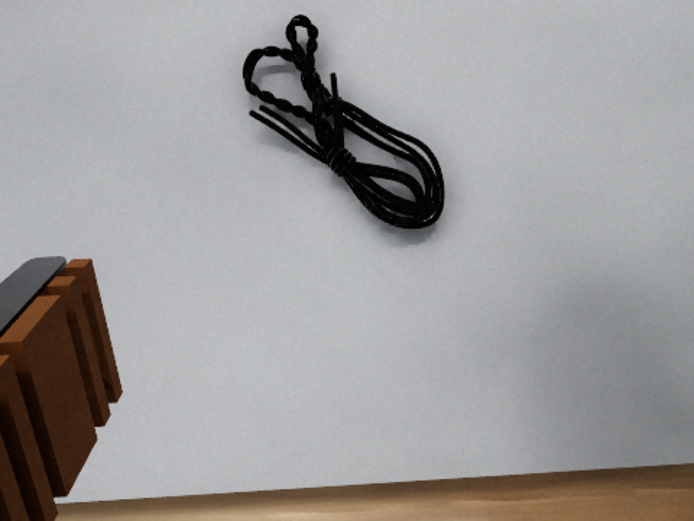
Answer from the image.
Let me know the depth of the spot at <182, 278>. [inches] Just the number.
7.6
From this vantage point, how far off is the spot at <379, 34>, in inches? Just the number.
8.2
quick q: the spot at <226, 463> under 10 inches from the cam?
Yes.
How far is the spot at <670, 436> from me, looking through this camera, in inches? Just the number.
6.8
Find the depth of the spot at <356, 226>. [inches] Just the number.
7.6
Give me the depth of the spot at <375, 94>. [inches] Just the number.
8.0
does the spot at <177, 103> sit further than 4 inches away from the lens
Yes.
